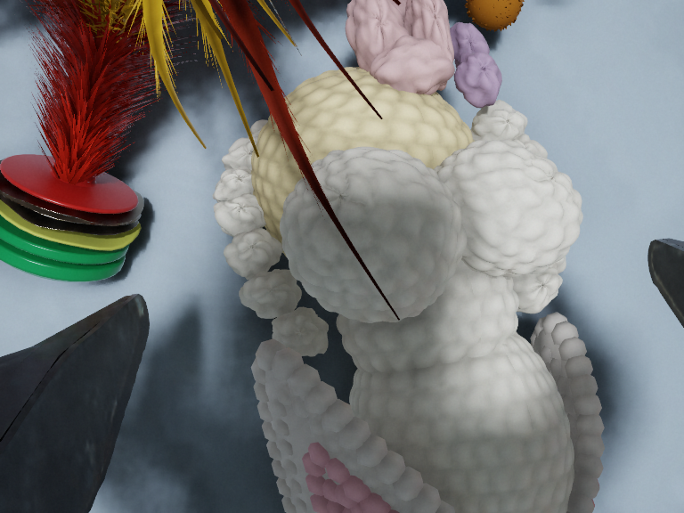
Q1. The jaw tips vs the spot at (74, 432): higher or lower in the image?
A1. higher

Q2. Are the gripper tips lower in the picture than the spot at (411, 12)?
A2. yes

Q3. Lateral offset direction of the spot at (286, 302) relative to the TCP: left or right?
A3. left

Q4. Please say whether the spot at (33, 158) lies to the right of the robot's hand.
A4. no

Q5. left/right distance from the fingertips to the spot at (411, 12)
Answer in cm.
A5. right: 0.6 centimetres

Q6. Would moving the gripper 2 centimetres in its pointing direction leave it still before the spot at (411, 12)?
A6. yes

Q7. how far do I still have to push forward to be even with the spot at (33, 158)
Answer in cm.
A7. 4.5 centimetres

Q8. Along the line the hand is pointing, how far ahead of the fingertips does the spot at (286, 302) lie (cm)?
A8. 1.5 centimetres

